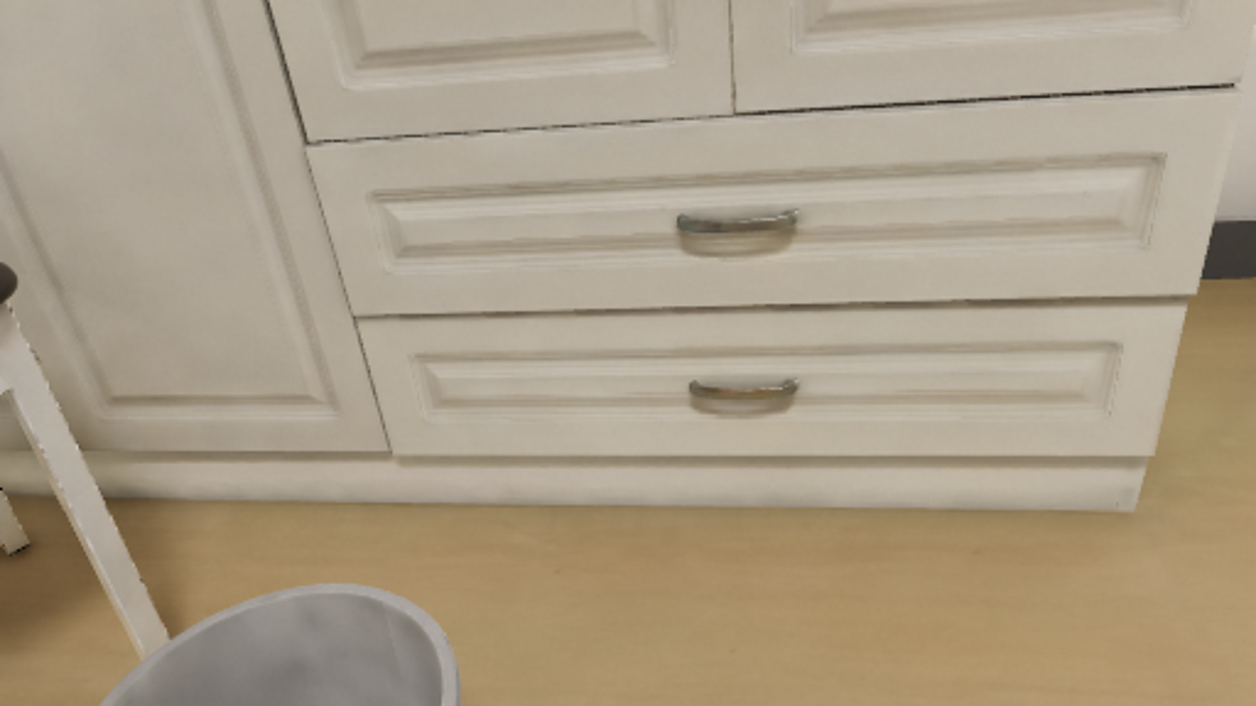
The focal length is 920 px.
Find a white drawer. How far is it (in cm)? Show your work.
Pixel: (1110, 388)
Endpoints: (375, 392), (1172, 374)
Size in the image = sqrt((1172 - 375)^2 + (392 - 374)^2) = 797 px
Physical size: about 79.1 cm
Distance from the camera = focal length * physical size / size in the image = 920 * 79.1 / 797 = 91.3 cm
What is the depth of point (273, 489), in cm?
111.8
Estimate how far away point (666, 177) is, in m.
0.824
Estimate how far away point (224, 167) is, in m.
0.886
